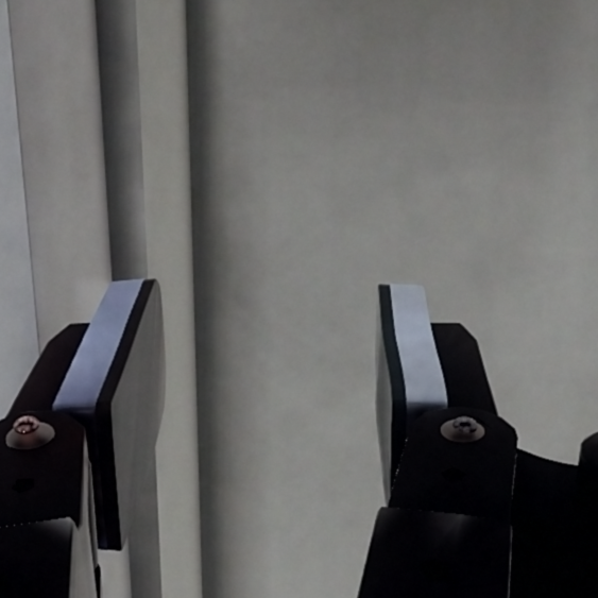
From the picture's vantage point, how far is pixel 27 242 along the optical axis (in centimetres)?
17.0

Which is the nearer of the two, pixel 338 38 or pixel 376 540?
pixel 376 540

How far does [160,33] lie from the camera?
0.24 metres

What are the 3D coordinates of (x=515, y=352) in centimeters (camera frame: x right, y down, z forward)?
(6.6, 1.6, 32.1)

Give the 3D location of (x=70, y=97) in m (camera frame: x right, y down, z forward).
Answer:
(-0.042, -0.037, 0.193)

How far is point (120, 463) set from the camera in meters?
0.13

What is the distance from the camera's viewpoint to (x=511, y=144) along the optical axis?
0.965 ft

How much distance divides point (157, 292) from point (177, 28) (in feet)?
0.42

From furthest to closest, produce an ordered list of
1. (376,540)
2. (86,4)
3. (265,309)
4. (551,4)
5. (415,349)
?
(265,309) > (551,4) > (86,4) > (415,349) > (376,540)

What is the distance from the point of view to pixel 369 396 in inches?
12.95

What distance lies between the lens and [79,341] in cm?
15.0

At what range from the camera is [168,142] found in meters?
0.26

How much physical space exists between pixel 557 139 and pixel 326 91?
67mm

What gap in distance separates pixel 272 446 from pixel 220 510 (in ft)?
0.10

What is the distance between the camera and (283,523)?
1.146 ft

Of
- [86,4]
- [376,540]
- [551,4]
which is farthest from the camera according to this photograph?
[551,4]

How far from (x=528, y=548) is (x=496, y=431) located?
0.042ft

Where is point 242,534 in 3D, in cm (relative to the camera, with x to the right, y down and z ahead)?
(-1.8, 7.7, 35.2)

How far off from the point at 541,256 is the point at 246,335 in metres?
0.09

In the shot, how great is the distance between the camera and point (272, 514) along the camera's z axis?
34.8 cm

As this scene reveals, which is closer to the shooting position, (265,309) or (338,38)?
(338,38)

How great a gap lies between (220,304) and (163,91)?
3.43 inches

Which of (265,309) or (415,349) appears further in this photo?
(265,309)
